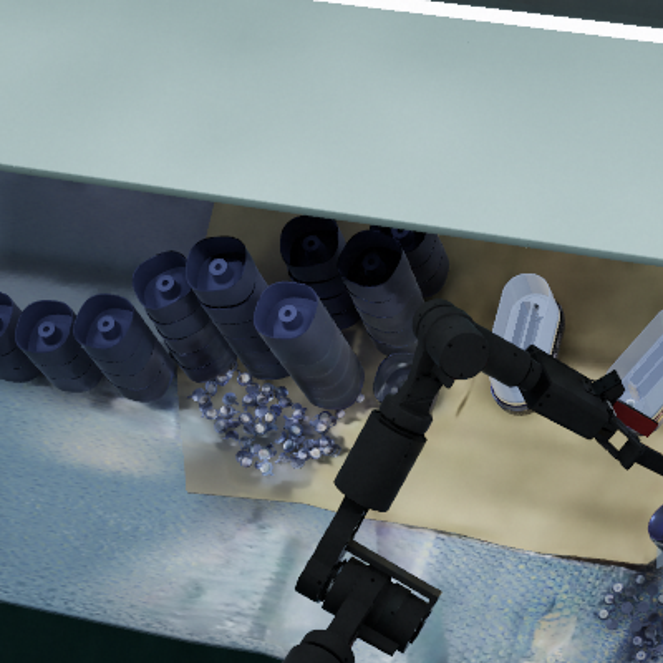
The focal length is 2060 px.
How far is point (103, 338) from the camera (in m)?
2.778
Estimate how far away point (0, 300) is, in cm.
288.3
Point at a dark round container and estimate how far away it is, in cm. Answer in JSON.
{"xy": [208, 272], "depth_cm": 268.3}
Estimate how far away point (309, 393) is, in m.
2.778
